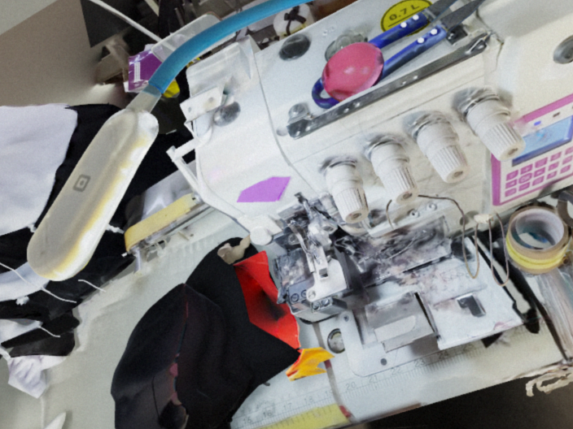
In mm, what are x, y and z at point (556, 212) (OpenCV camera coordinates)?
(241, -2, 283)

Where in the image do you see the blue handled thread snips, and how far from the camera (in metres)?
[335, 79], 0.199 metres

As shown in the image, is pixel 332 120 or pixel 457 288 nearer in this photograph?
pixel 332 120

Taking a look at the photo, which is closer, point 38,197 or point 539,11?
point 539,11

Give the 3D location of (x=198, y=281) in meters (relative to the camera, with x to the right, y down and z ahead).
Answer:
(-0.114, 0.088, 0.488)

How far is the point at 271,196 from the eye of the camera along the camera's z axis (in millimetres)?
253

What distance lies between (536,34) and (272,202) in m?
0.197

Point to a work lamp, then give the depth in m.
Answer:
[110,149], 0.162 m

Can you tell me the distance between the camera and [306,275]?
0.328 m

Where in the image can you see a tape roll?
[527,259]

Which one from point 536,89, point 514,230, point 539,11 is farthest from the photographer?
point 514,230

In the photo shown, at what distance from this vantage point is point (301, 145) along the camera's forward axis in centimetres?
21.5

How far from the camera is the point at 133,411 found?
0.347m

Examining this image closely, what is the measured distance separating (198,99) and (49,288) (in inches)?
14.27

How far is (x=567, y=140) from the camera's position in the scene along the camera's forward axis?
232 millimetres

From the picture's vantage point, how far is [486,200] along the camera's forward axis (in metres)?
0.300

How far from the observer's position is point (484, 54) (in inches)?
7.58

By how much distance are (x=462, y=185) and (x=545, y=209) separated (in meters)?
0.085

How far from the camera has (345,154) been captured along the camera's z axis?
22.6 cm

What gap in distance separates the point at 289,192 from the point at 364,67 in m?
0.103
